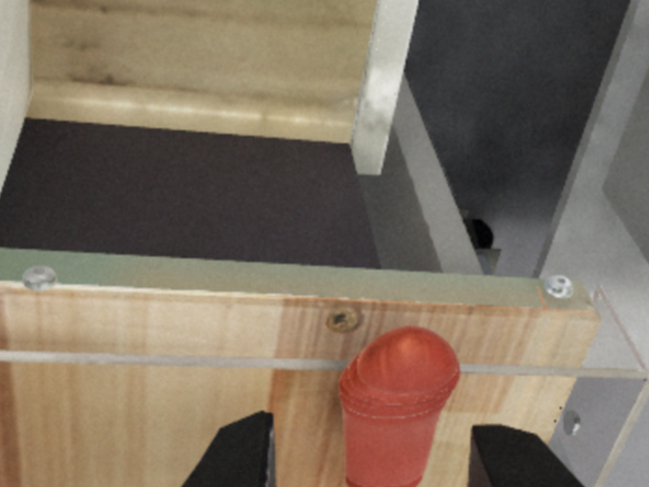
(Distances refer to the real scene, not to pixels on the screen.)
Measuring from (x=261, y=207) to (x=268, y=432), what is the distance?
0.083 meters

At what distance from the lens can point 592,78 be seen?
0.751 m

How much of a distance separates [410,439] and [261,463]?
45 mm

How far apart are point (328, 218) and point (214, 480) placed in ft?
0.326

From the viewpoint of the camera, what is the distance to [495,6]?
2.308 feet

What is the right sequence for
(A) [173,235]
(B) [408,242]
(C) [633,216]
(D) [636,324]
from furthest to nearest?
1. (D) [636,324]
2. (C) [633,216]
3. (B) [408,242]
4. (A) [173,235]

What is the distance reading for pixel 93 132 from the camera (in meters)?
0.244

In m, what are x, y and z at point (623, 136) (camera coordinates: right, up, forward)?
(0.196, 0.070, 0.576)

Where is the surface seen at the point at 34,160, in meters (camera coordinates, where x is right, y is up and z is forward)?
(-0.075, 0.021, 0.228)

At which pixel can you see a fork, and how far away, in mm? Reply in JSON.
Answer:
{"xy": [400, 383], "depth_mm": 146}

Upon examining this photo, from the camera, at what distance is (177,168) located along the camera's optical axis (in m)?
0.236

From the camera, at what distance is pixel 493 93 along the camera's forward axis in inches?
29.51

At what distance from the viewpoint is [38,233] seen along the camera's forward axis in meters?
0.204

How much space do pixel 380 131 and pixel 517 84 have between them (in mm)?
520

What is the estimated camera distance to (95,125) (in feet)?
0.812

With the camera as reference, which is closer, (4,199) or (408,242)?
(4,199)

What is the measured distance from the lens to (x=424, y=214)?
0.822ft

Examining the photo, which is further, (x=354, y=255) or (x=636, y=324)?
(x=636, y=324)
